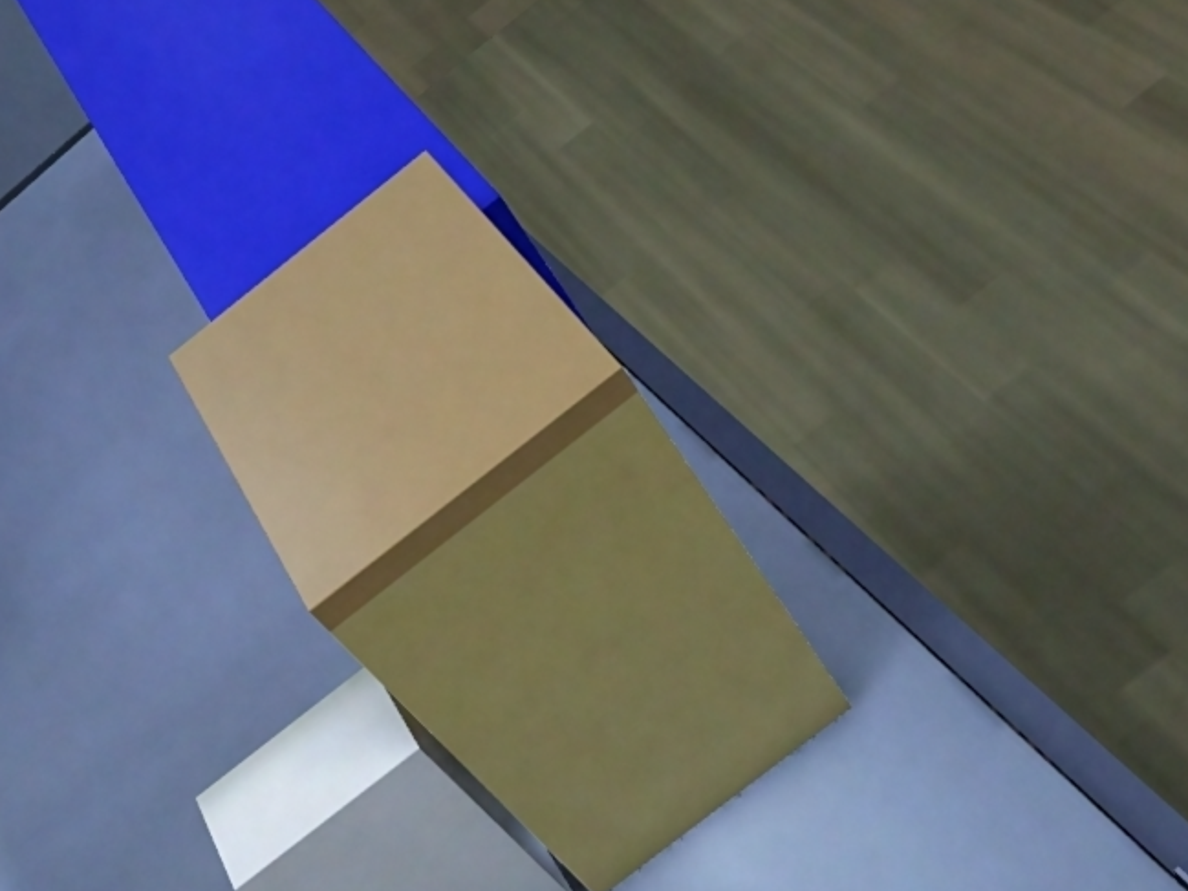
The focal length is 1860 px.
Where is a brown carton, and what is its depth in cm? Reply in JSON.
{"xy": [405, 397], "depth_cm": 44.8}
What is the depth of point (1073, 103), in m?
2.391
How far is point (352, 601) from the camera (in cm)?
42.6
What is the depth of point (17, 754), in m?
0.695
